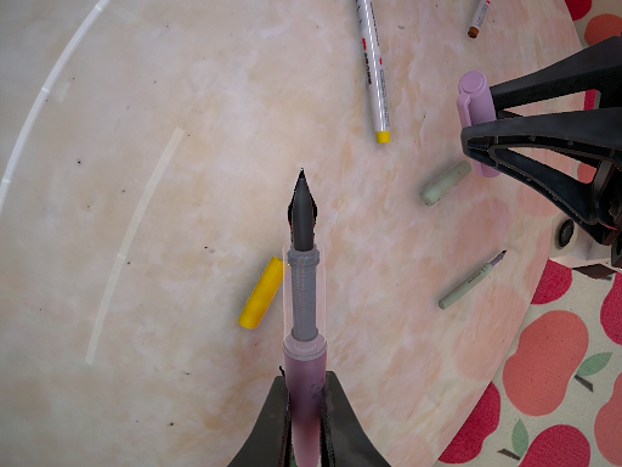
Query: Give an estimate of the distance between the pink pen cap near (473,110) and the spot at pixel (112,76). [cm]
Result: 15.5 centimetres.
Query: Between the light green pen cap near (439,193) and the yellow pen cap near (265,291), which is nearer the lens?
Result: The yellow pen cap.
Query: How far would I have to move to get from the yellow pen cap near (265,291) to the spot at pixel (290,124) in a straight line? [cm]
Result: 9.0 centimetres.
Query: Verify: the spot at pixel (290,124) has smaller depth from the camera than the spot at pixel (75,245). (Y/N)
Result: N.
Query: Give me the range from the camera to the pink pen cap near (473,110). [cm]
Result: 10.2 centimetres.
